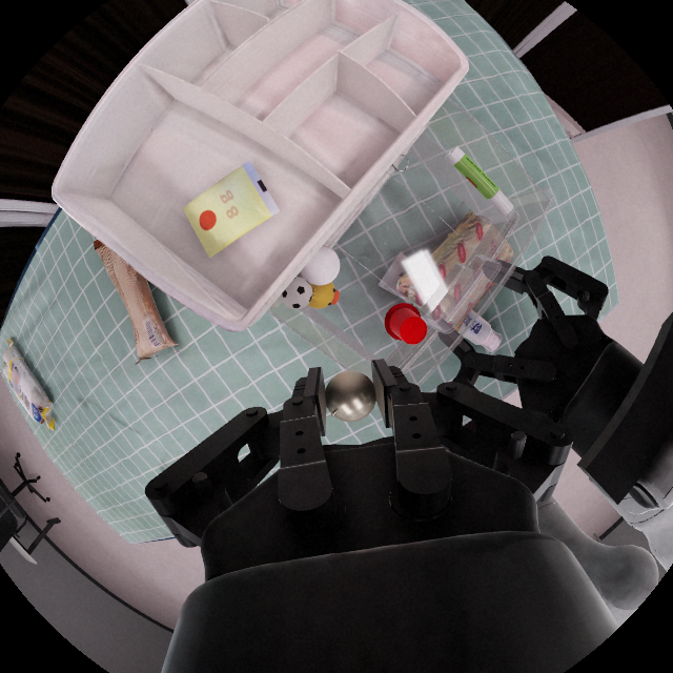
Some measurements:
1. Depth ordering question: the brown snack packet at <134, 296> in front of the bell at <355, 401> relative to the camera?
No.
2. Can you see whether the red cup at <400, 324> or the spot at <340, 463> is farther from the camera?
That's the red cup at <400, 324>.
3. depth of the yellow packet at <213, 220>
(Unit: centimeters)
13.9 cm, roughly.
4. Estimate depth: the spot at <492, 388>. (Unit: centimeters)
Its depth is about 39.2 cm.
5. please estimate depth for the spot at <422, 426>
(Unit: centimeters)
I'd estimate 7.6 cm.
